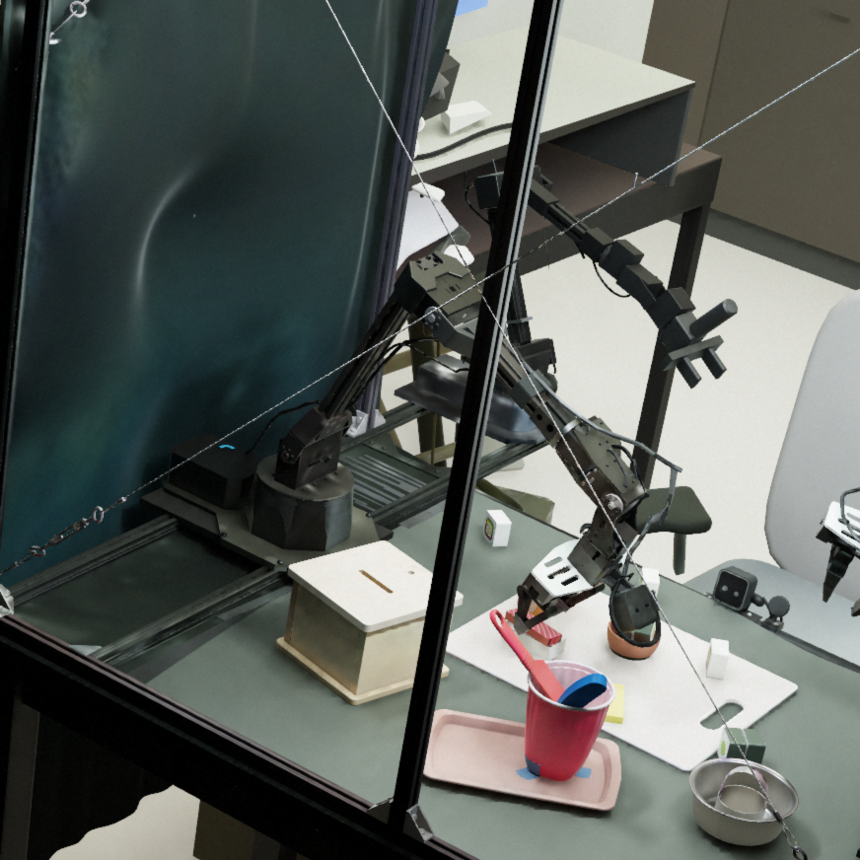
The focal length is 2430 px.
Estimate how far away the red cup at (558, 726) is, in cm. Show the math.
True span ≈ 8.2 cm
Opposite edges: (525, 722), (599, 731)
Apparent span = √((599 - 525)² + (731 - 722)²) = 75 px
Depth = focal length · true span / apparent span = 2430 · 8.2 / 75 = 265.7 cm
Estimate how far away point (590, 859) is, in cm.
258.6
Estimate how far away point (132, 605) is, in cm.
290.1
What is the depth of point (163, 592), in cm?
294.0
